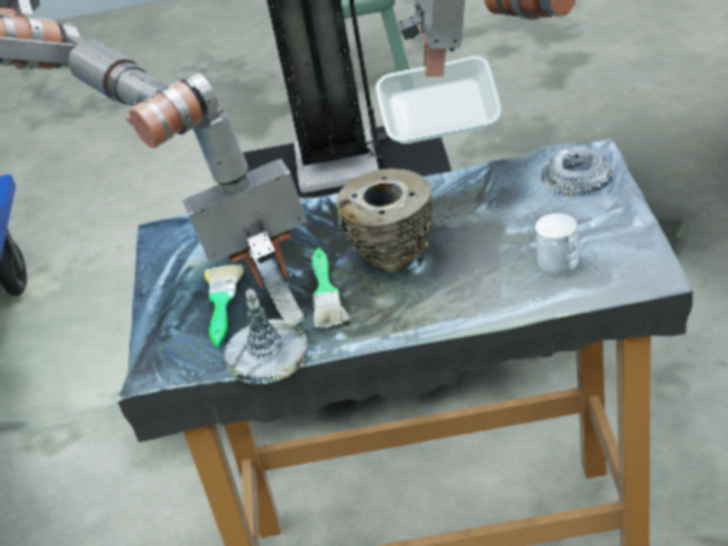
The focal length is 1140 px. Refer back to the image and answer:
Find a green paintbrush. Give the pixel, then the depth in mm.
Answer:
(213, 276), 1667 mm

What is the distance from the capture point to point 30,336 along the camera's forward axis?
109.56 inches

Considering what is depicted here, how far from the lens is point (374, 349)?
4.961 ft

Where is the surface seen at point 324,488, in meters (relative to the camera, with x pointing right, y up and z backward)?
(-0.078, -0.427, -2.261)

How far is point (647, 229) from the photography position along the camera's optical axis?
1621 millimetres

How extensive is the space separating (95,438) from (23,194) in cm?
110.0

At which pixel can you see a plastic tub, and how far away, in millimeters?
(418, 120), 1667 millimeters

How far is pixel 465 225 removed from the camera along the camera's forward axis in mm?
1694

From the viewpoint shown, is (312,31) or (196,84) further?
(312,31)

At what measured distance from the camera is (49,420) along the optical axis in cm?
253.8

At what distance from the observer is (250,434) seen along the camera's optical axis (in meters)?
2.024

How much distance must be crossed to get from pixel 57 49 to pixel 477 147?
5.700ft

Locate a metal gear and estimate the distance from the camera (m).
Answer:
(563, 182), 1.707 m

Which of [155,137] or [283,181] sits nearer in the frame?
[155,137]

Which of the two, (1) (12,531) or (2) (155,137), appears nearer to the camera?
(2) (155,137)

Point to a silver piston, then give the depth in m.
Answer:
[556, 259], 1.561 m

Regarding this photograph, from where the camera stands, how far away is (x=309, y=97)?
2.341 metres

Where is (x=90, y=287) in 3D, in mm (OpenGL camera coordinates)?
(-696, -38, -2900)

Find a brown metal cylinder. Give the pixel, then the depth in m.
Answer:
[386, 212], 1.555 m

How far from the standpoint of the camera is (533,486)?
218.5 centimetres

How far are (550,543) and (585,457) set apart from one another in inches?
7.06

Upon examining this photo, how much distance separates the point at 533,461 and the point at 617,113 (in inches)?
50.76
